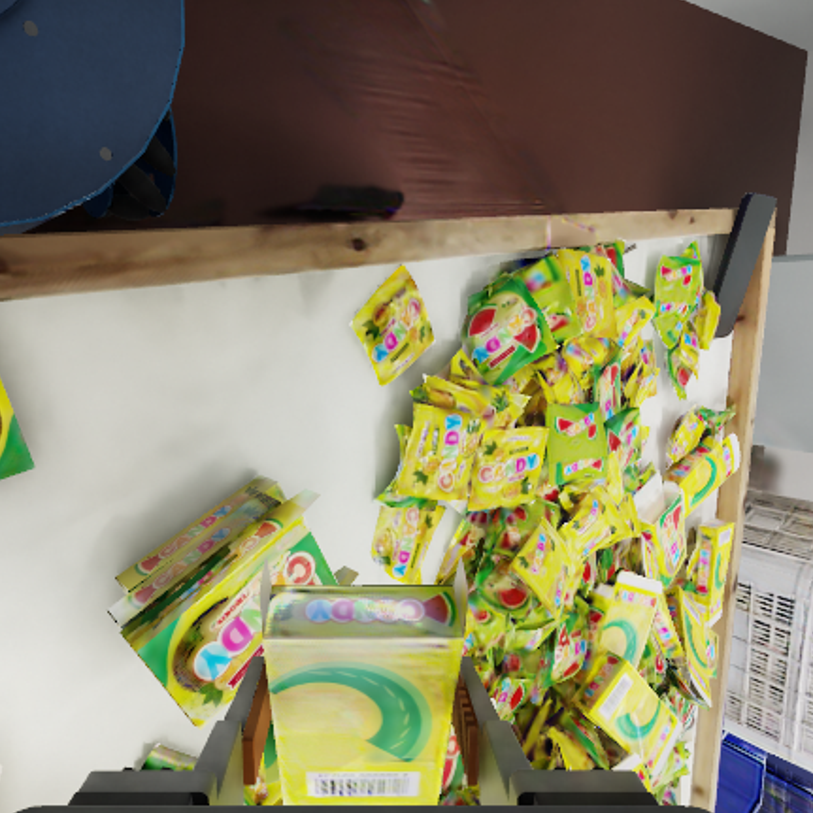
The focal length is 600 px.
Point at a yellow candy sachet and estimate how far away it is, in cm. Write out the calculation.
Position in the image: (402, 529)
Edge pixels: (390, 576), (413, 507)
Span in the image = sqrt((413 - 390)**2 + (576 - 507)**2) = 73 px
True span ~ 5.1 cm
Depth = focal length * true span / span in the image = 600 * 5.1 / 73 = 41.9 cm
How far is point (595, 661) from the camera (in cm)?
52.3
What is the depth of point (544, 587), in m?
0.439
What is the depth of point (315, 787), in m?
0.207
